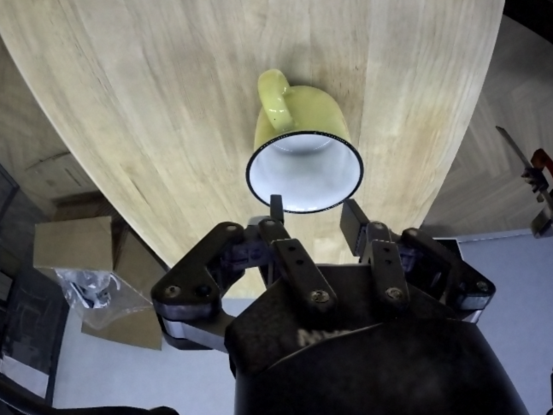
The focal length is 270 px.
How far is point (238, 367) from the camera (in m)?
0.065
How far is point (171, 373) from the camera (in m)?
1.450
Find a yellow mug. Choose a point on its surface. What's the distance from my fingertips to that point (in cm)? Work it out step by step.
Where the fingertips would meet: pixel (311, 209), depth ~ 17.9 cm
Yellow mug: pixel (288, 121), depth ~ 18.5 cm
Forward = object depth - fingertip depth = 18.5 - 17.9 = 0.6 cm
Right of the fingertips ~ -1.5 cm
Down from the fingertips ~ -6.3 cm
Distance = sqrt(forward**2 + right**2 + down**2) = sqrt(0.6**2 + (-1.5)**2 + (-6.3)**2) = 6.5 cm
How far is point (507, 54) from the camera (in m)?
0.673
